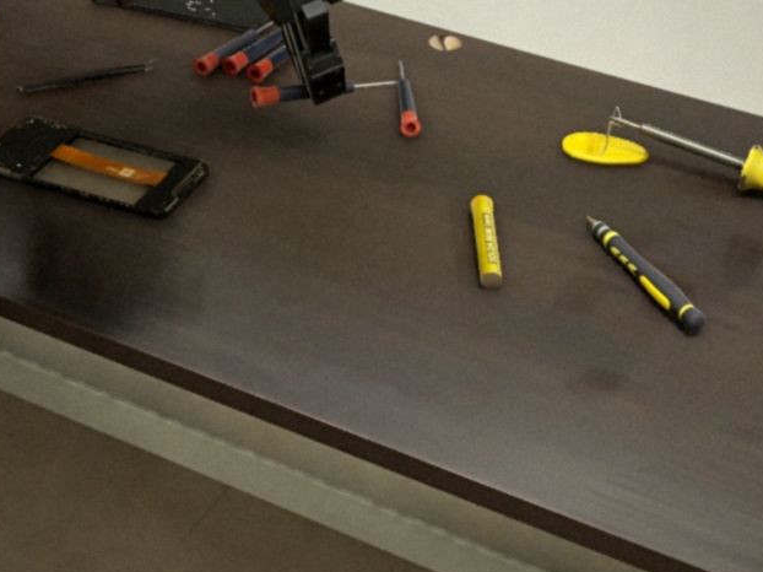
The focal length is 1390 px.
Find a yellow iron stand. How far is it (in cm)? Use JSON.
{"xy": [599, 146], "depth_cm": 110.4}
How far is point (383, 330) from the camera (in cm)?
90.7
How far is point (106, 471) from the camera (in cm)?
177.8
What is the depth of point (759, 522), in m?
0.792
